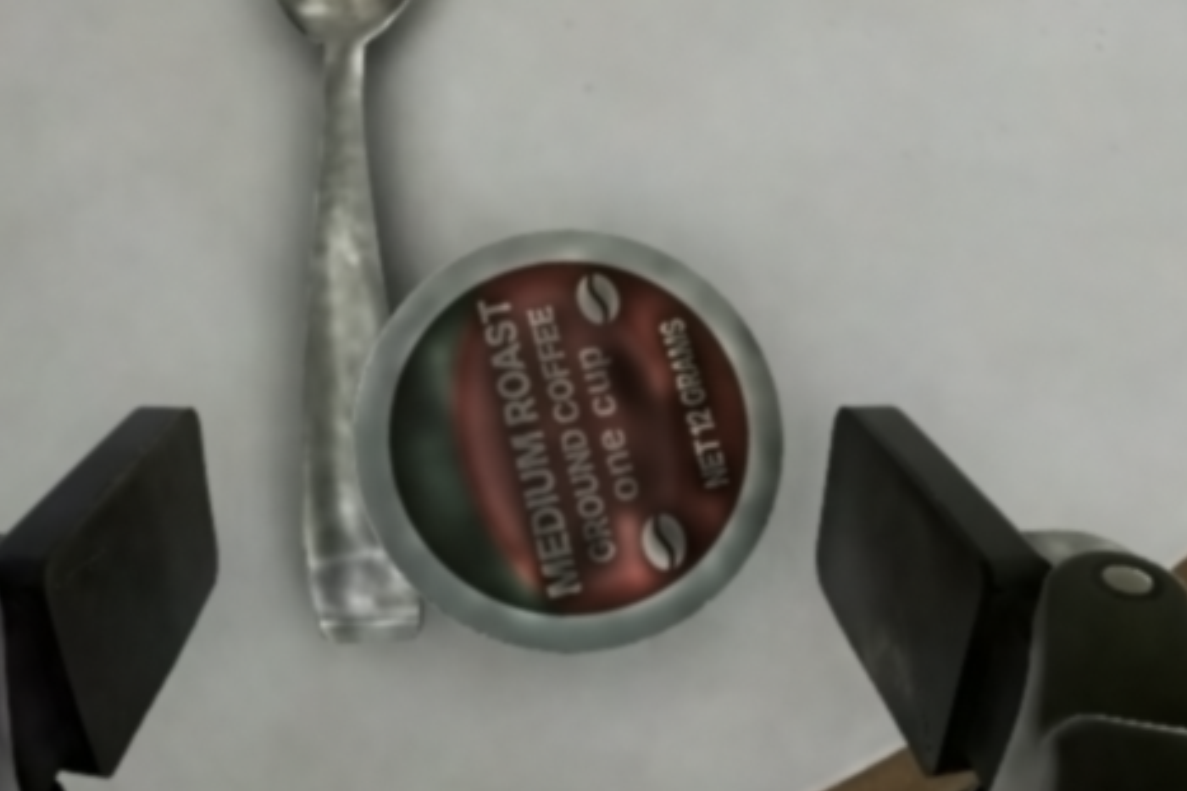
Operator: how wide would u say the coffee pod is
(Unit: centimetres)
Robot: 4.9 cm
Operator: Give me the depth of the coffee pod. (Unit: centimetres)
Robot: 9.9 cm
